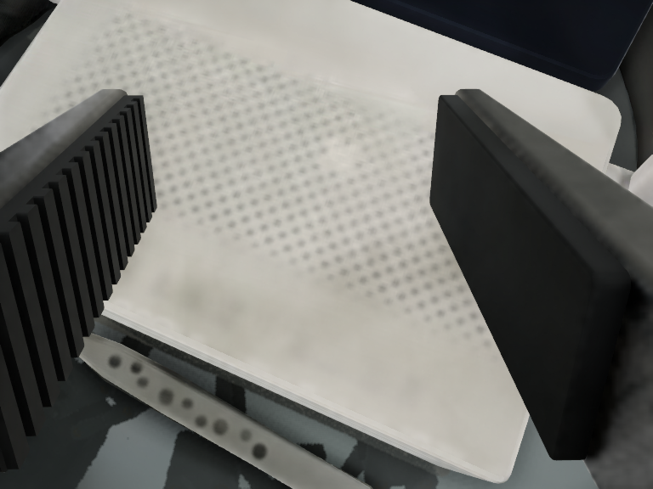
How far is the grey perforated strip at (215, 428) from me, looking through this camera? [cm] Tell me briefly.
Approximately 15.6 cm.
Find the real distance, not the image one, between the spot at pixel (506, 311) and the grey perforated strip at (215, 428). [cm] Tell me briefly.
About 10.6 cm.
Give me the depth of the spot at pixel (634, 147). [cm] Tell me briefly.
Its depth is about 19.6 cm.
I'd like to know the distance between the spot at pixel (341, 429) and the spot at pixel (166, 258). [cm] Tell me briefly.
Roughly 6.5 cm.
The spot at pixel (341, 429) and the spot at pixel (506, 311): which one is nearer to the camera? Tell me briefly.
Pretty sure it's the spot at pixel (506, 311).
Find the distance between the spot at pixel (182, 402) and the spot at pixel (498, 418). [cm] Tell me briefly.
It's about 7.7 cm.
